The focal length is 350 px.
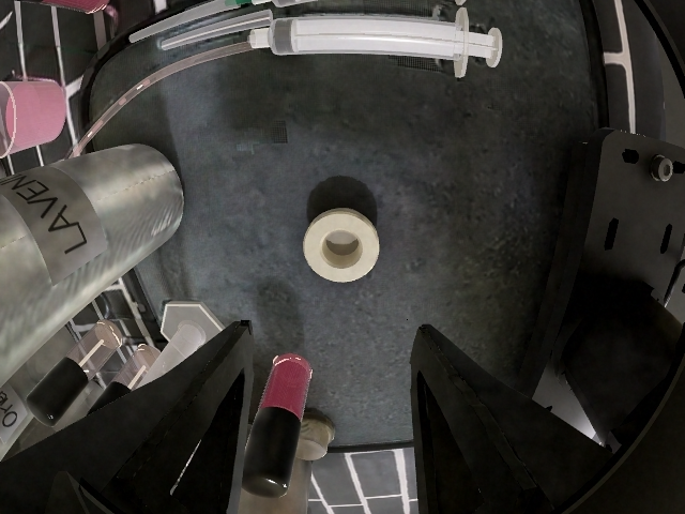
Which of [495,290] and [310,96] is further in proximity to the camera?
[495,290]

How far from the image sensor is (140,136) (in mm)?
161

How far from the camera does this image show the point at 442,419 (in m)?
0.084

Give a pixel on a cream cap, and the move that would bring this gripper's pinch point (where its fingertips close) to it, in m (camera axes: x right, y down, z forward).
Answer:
[330, 253], offset (-0.003, -0.026, 0.067)

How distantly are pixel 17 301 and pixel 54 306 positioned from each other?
17 mm

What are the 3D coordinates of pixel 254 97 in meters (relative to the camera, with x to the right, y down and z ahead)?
(-0.042, -0.075, 0.151)

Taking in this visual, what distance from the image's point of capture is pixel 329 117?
15.4 cm

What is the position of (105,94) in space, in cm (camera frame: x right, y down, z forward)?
(-13.2, -9.0, 15.1)

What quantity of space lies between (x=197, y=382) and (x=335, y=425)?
20.3 centimetres

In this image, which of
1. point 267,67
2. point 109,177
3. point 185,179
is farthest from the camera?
point 185,179

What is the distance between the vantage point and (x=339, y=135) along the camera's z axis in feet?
0.515

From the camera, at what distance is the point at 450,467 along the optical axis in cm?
7.6

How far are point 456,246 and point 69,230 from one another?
17.1cm

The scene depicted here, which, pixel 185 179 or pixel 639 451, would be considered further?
pixel 185 179

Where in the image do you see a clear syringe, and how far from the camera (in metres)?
(393, 36), 0.122 metres

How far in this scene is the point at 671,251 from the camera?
0.398 ft

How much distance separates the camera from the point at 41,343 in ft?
0.277

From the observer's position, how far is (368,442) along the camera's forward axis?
0.243m
